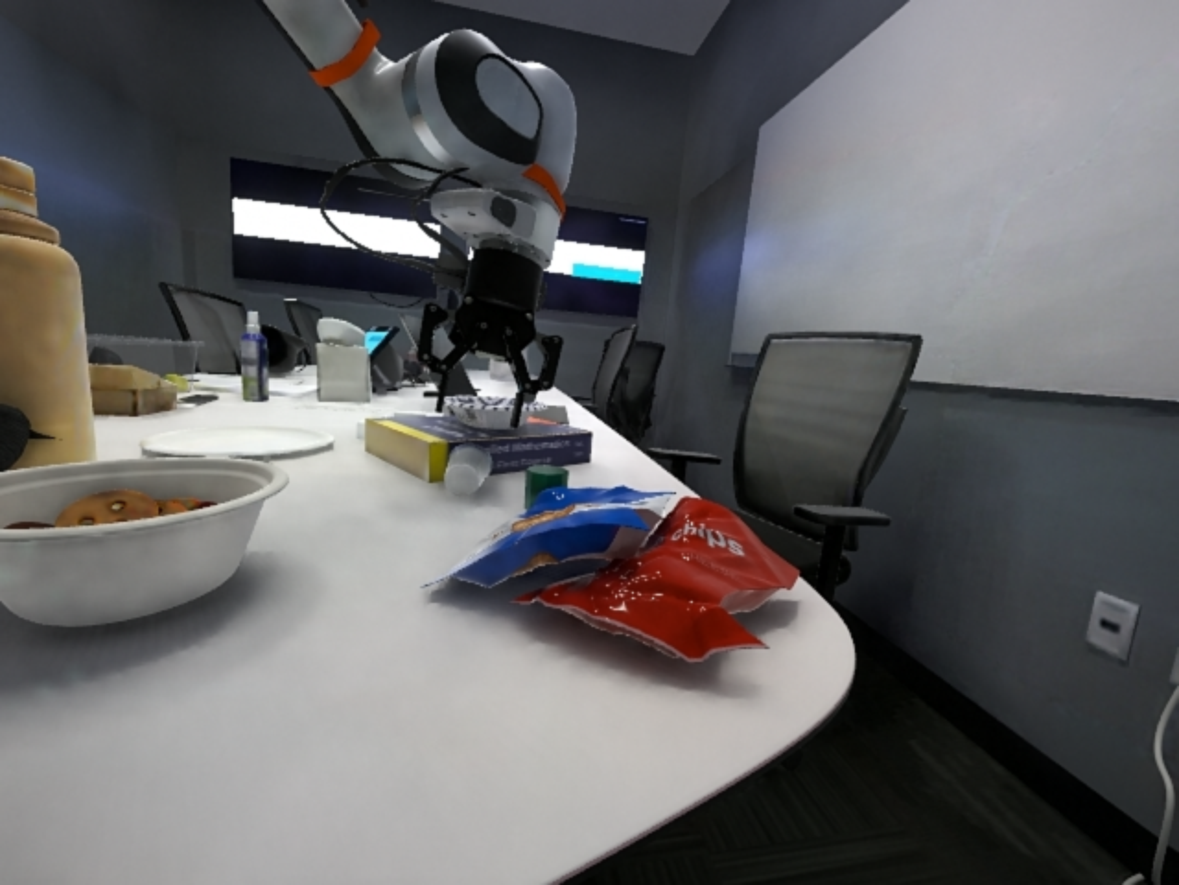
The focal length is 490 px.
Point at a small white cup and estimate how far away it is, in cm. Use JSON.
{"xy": [465, 482], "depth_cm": 48.5}
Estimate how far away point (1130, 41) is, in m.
1.031
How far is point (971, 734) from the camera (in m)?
1.313
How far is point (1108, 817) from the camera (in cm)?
102.2
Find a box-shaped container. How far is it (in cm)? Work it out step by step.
Location: (343, 358)
Endpoints: (344, 320), (344, 401)
Apparent size = 401 - 320 = 81 px
True size: about 18.3 cm
Depth = focal length * true size / apparent size = 490 * 18.3 / 81 = 110.7 cm
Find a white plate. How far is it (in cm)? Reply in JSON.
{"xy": [236, 441], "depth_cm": 64.9}
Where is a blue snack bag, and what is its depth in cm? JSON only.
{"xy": [597, 519], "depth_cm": 25.9}
